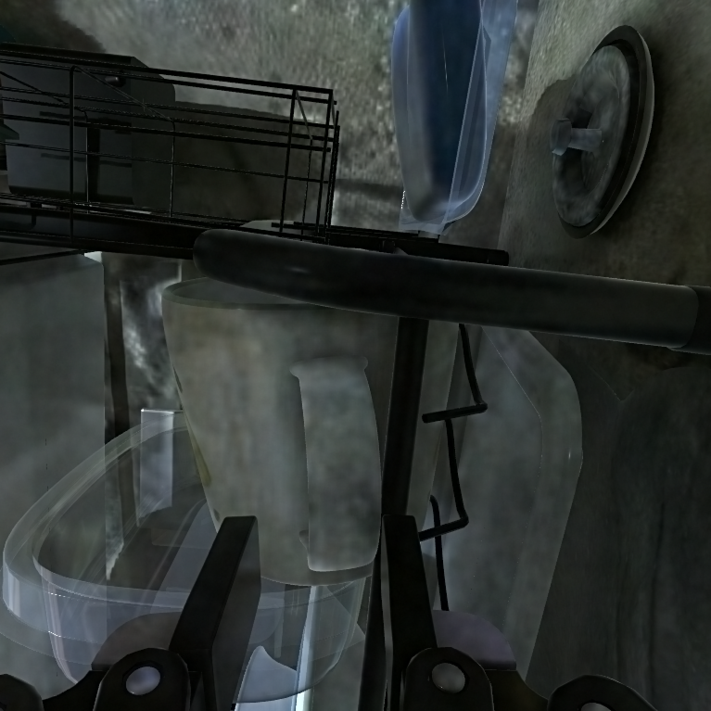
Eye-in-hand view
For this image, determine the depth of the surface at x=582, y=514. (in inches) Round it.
8 inches
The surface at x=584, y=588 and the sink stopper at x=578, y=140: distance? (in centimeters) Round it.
17 centimeters
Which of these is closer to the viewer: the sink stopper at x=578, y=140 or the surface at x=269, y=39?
the sink stopper at x=578, y=140
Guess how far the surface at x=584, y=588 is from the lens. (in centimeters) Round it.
18 centimeters
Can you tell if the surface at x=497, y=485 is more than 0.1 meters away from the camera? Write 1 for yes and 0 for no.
1
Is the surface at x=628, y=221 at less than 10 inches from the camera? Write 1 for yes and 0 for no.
1
